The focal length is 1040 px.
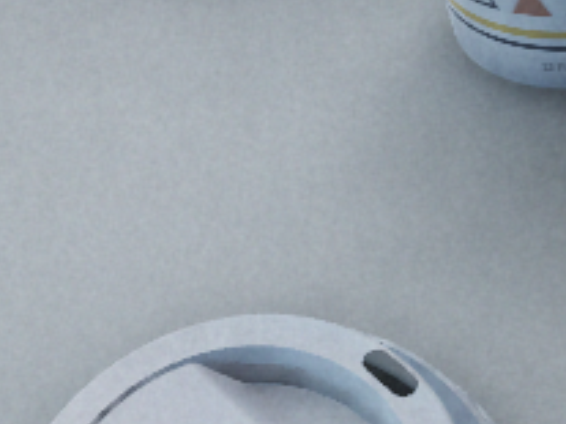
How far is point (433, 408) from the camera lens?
0.527 feet

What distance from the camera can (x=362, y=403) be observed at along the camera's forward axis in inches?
6.70

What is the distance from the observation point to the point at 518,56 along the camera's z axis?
8.89 inches

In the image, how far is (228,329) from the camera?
181 mm

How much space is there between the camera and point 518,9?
0.702 ft
